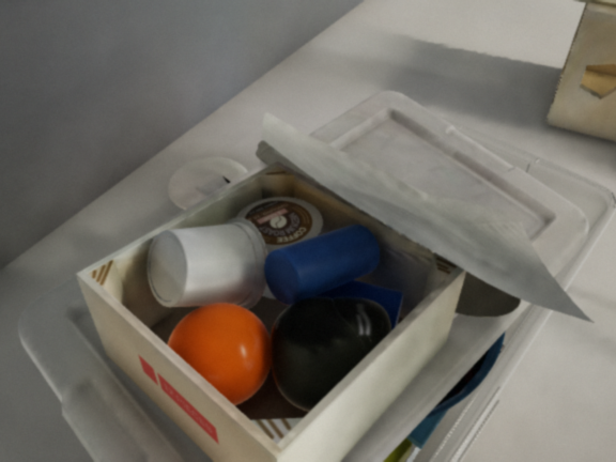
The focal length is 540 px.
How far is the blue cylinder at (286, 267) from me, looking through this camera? 26.1 cm
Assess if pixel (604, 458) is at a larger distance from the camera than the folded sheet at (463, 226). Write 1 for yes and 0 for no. 1
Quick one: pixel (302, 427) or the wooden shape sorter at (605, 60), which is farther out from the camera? the wooden shape sorter at (605, 60)
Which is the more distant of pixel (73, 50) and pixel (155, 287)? pixel (73, 50)
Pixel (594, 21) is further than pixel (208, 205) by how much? 24.0 cm
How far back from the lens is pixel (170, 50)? 56.3 cm
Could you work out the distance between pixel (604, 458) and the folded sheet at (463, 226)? 21.0 cm
